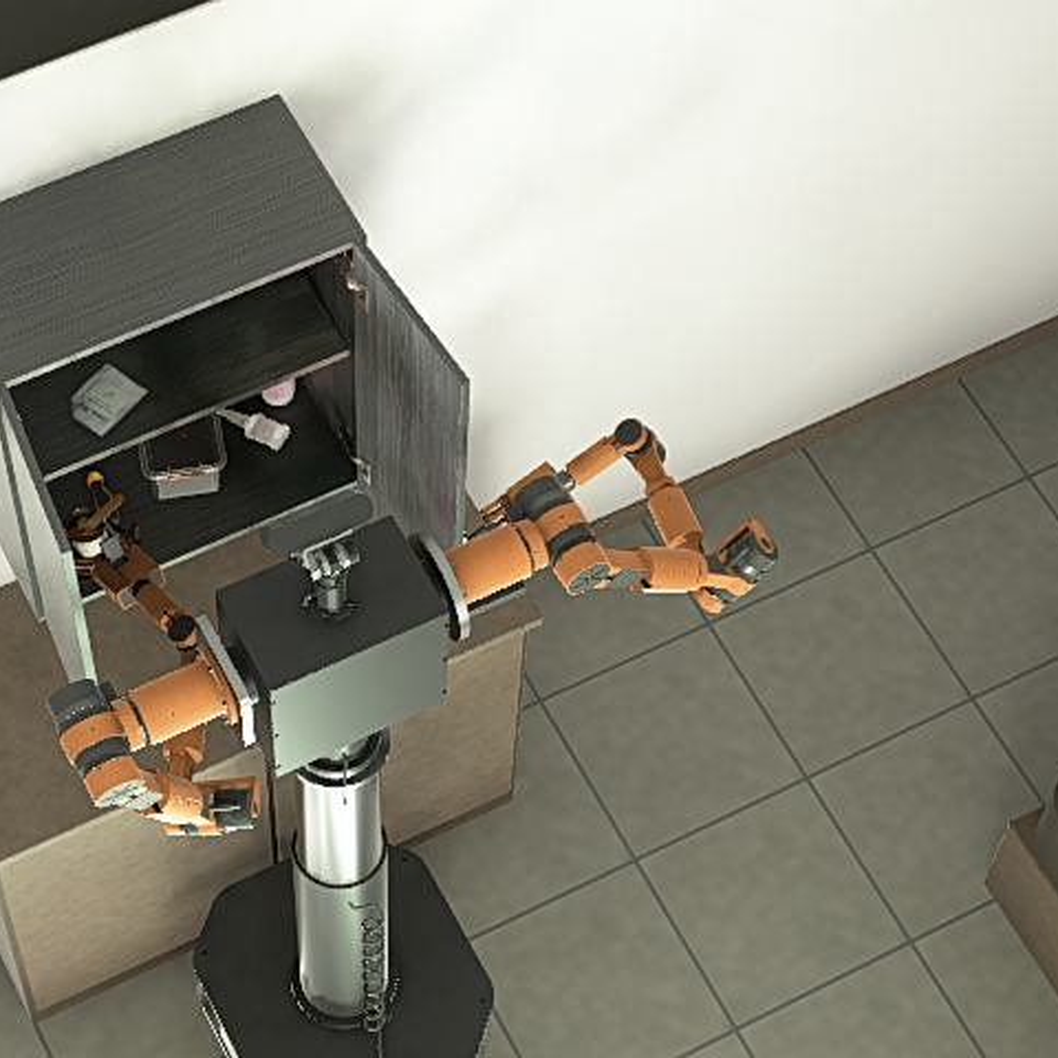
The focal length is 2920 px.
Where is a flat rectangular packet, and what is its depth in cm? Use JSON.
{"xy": [109, 393], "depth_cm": 455.7}
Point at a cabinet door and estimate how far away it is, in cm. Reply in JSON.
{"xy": [45, 536], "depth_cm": 419.7}
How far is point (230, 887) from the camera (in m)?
5.356
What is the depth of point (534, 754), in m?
5.953
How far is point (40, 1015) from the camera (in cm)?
561.2
